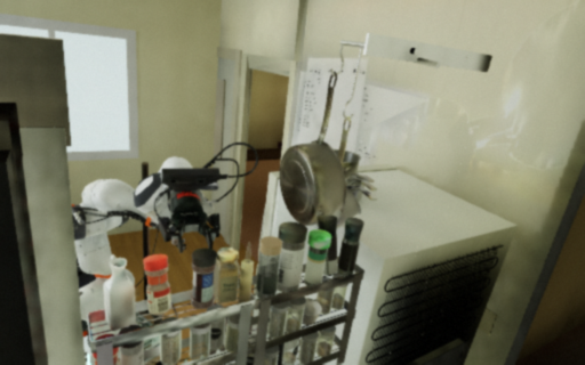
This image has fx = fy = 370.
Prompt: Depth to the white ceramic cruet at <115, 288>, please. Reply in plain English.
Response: The depth is 0.65 m.

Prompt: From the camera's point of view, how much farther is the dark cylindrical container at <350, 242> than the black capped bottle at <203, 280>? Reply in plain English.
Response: That's about 0.17 m.

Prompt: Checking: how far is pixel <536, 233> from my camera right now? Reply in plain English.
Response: About 1.44 m from the camera.

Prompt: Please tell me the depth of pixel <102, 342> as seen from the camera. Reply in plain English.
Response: The depth is 0.63 m.

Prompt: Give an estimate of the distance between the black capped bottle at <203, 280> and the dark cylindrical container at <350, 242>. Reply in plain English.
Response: Just about 0.37 m.

